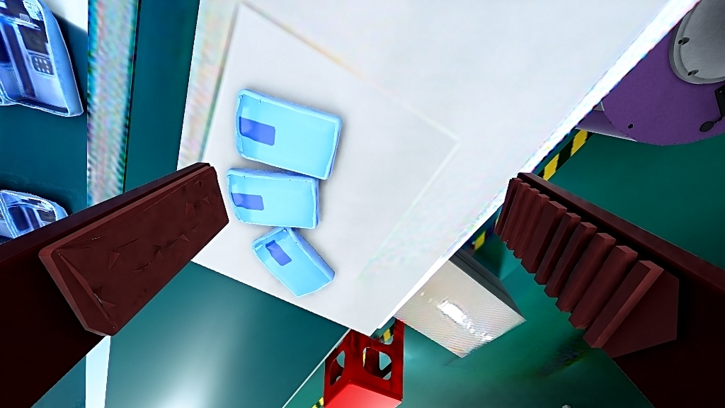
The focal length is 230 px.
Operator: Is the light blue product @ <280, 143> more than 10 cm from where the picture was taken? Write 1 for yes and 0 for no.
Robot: 1
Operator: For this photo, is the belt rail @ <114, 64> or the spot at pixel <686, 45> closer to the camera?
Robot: the belt rail @ <114, 64>
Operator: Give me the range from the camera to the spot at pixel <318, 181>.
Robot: 25.4 cm
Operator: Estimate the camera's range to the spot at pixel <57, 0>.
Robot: 21.1 cm
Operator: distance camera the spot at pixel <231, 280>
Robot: 35.6 cm
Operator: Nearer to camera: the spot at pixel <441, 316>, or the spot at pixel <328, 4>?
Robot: the spot at pixel <328, 4>
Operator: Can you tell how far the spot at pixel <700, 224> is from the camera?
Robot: 109.4 cm
